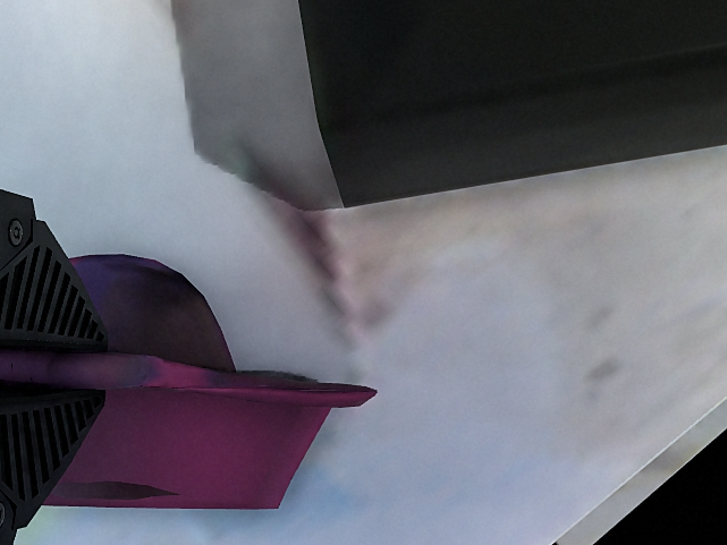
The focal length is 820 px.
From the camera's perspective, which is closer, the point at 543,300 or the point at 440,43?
the point at 440,43

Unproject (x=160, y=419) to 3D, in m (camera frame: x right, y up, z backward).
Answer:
(-0.060, -0.044, -0.246)

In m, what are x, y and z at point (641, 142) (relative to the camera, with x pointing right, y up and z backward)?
(0.074, 0.035, -0.218)

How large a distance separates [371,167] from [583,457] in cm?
11.2

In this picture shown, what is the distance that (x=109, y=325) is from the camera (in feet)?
0.825

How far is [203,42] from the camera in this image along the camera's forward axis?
9.84 inches

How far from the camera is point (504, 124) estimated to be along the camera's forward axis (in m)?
0.201

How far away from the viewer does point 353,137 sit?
7.84 inches

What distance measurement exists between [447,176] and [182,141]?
85mm

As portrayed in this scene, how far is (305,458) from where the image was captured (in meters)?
0.256

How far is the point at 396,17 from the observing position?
0.623ft

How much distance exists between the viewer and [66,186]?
0.256 metres

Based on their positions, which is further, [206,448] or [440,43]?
[206,448]

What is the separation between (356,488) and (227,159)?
10.9cm

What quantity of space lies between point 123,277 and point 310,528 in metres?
0.097

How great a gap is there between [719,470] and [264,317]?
0.586 m

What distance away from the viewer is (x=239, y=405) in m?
0.244

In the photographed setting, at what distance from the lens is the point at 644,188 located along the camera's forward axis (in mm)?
244

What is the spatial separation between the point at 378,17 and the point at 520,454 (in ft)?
0.451

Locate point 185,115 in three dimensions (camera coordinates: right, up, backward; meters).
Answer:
(-0.054, 0.048, -0.252)
